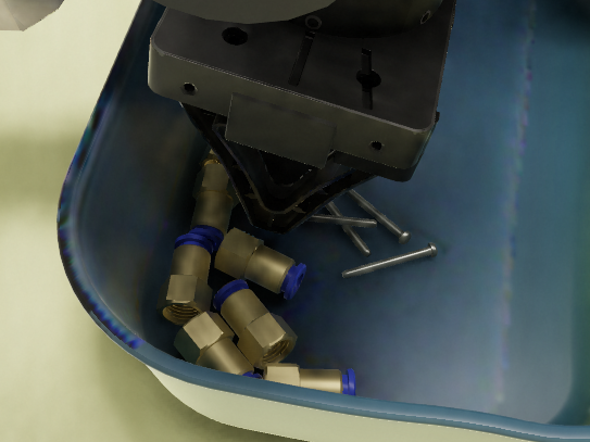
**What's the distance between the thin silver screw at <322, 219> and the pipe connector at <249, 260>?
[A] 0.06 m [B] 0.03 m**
B

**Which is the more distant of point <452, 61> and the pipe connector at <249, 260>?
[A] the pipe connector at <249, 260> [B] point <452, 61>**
B

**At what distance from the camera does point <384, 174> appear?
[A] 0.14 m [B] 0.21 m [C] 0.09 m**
B

